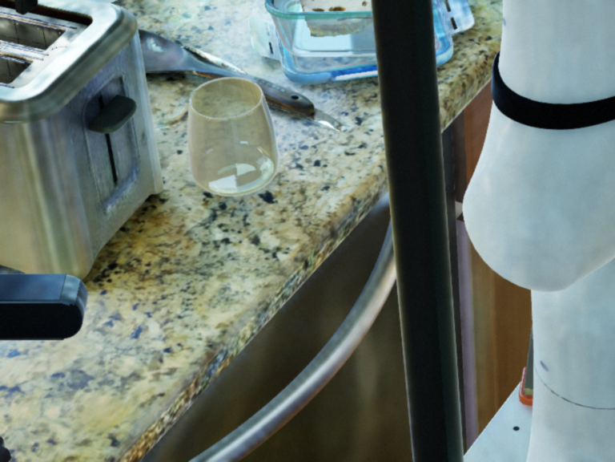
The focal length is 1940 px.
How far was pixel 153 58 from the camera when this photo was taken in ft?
6.46

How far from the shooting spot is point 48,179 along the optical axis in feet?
5.30

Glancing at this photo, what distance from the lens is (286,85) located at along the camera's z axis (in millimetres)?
1918

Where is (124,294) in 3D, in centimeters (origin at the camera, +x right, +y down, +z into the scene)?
(-15.9, 5.5, 168.4)

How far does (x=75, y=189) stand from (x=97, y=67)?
0.10 metres

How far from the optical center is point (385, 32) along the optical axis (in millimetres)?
948

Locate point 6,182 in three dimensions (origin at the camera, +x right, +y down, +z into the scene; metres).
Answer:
(-0.252, -0.041, 1.623)

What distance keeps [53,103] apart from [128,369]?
0.748ft

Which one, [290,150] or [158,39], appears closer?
[290,150]

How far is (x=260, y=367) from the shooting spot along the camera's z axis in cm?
182.1

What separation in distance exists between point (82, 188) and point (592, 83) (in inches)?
22.44

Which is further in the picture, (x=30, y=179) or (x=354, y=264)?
(x=354, y=264)

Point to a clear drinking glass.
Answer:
(248, 140)

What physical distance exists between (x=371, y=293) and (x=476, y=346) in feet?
1.33

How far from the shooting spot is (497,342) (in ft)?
7.41

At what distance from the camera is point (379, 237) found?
1.95 m

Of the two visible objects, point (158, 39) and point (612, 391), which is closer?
point (612, 391)

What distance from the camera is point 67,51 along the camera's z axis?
1.64 m
